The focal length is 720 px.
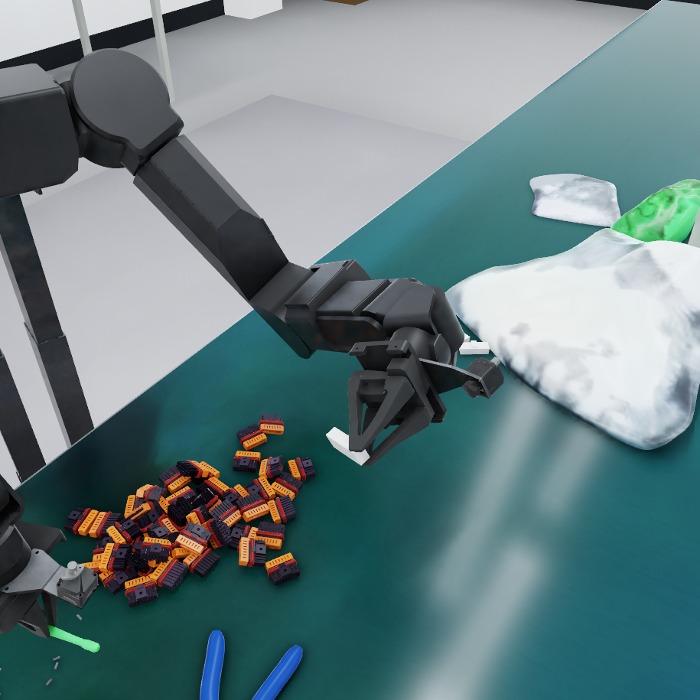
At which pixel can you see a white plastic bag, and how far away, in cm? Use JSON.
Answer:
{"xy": [624, 349], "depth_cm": 109.7}

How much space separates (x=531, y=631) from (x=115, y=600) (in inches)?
18.97

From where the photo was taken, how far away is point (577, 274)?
1255 mm

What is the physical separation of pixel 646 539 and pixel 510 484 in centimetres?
18.2

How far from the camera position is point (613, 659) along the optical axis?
0.786m

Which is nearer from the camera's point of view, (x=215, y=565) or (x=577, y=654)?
(x=577, y=654)

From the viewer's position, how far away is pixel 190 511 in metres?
0.916

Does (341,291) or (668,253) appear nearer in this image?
(341,291)

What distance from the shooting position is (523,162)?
181.9 centimetres

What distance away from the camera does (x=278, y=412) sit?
109.9cm

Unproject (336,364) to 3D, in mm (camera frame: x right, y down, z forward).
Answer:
(-23, 24, 1190)

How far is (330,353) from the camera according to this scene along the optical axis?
121.2 cm

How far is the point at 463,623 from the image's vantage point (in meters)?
0.822

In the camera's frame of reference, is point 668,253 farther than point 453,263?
No

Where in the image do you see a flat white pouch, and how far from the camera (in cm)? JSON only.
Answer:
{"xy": [597, 204], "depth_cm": 161.3}

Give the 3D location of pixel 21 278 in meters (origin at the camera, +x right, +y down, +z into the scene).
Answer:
(-0.487, -0.105, 1.078)

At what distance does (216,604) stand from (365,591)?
175mm

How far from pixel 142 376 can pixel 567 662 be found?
1.949 meters

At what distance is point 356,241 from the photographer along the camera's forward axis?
150.8 centimetres
